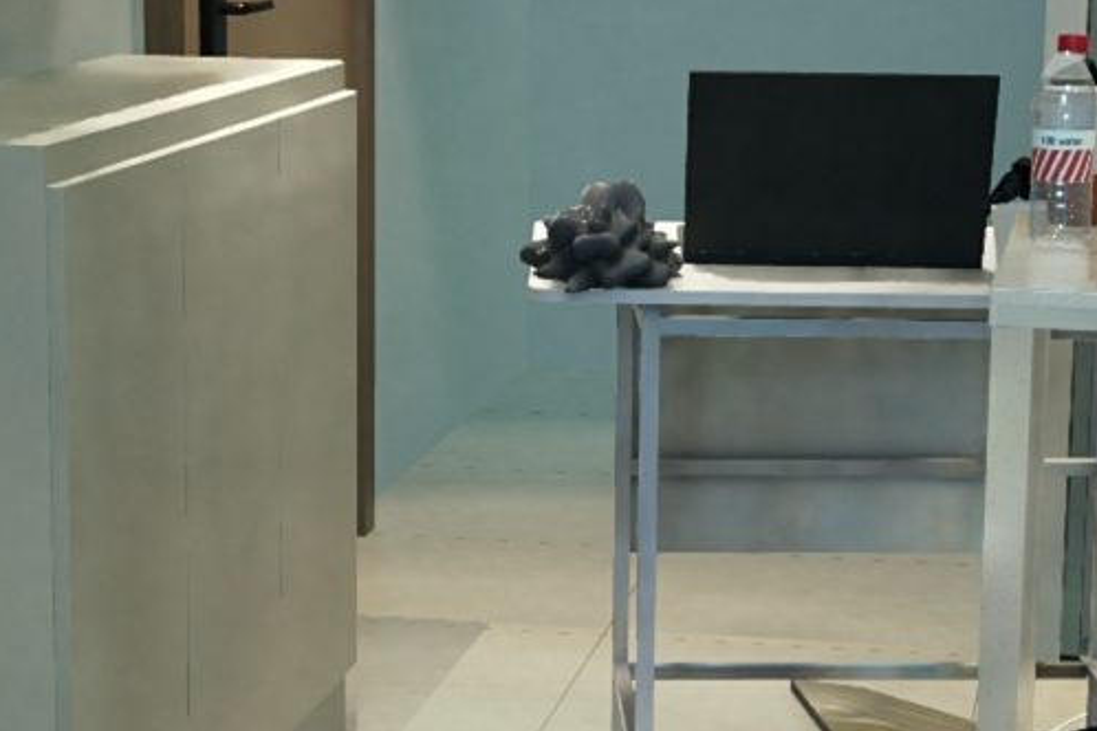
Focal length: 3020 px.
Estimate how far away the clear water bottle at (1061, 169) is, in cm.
308.3
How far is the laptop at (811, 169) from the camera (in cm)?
354.3
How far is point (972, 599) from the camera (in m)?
5.067
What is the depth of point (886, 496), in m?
4.028
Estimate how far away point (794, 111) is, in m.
3.498
